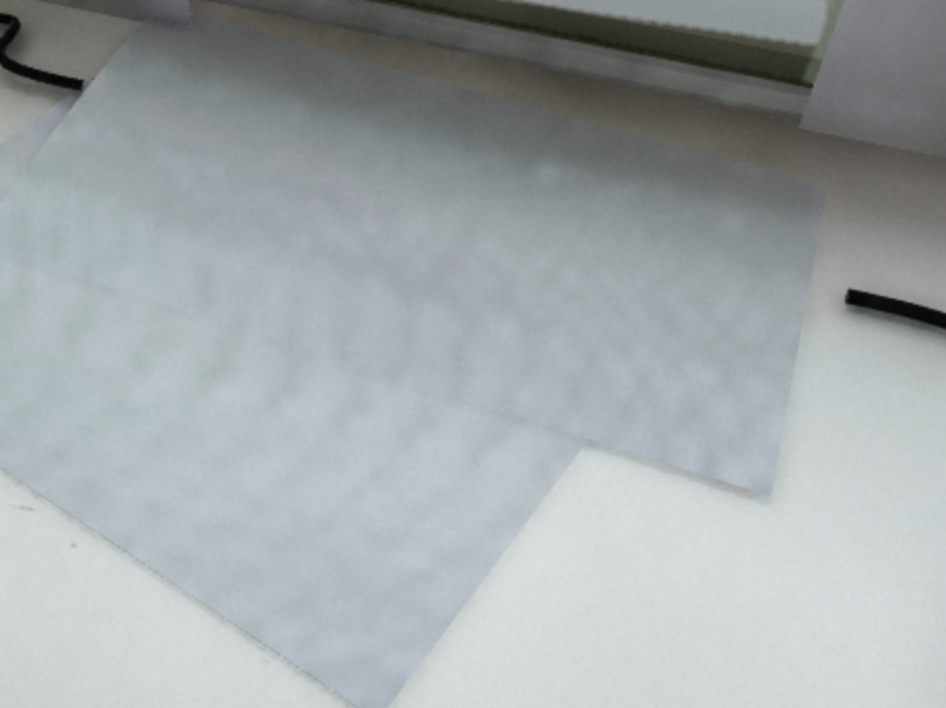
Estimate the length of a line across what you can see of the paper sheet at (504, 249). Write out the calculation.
Real span ≈ 29.4 cm
Edge pixels: (66, 115), (798, 340)
Apparent span = √((798 − 66)² + (340 − 115)²) = 766 px
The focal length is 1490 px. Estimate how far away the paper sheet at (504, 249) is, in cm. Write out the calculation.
Distance from the camera = focal length × real span / apparent span = 1490 × 29.4 / 766 = 57.2 cm
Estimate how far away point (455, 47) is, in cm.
65.7
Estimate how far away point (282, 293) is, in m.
0.54
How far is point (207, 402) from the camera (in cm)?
50.6
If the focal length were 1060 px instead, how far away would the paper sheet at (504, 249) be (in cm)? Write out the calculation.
Distance from the camera = focal length × real span / apparent span = 1060 × 29.4 / 766 = 40.7 cm
